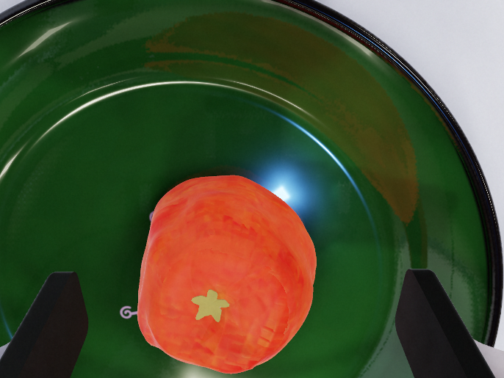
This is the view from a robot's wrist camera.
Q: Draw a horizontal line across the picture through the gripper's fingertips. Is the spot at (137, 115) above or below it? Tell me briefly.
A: The spot at (137, 115) appears above the gripper's fingertips in the picture.
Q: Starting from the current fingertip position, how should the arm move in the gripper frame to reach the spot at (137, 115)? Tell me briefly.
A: Head 4 cm left, 3 cm up and 6 cm forward.
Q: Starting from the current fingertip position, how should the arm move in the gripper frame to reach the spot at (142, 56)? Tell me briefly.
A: Head 3 cm left, 5 cm up and 5 cm forward.
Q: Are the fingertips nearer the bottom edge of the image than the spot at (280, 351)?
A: No.
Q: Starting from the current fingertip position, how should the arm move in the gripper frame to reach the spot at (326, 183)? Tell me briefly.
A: Head 3 cm right, 0 cm up and 5 cm forward.
